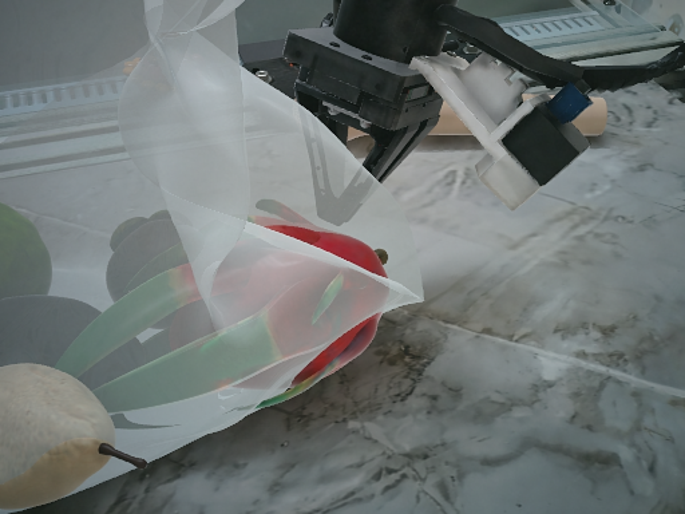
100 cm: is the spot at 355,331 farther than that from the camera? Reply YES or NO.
NO
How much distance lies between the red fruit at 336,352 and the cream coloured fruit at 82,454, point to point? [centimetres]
About 12.9 cm
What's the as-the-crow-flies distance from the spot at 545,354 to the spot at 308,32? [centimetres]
About 21.9 cm
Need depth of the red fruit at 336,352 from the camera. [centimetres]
About 42.3 cm
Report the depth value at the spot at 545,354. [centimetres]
About 48.5 cm
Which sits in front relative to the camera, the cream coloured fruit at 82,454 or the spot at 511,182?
The cream coloured fruit at 82,454
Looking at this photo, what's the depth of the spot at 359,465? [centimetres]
About 42.5 cm
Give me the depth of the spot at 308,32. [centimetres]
About 42.7 cm
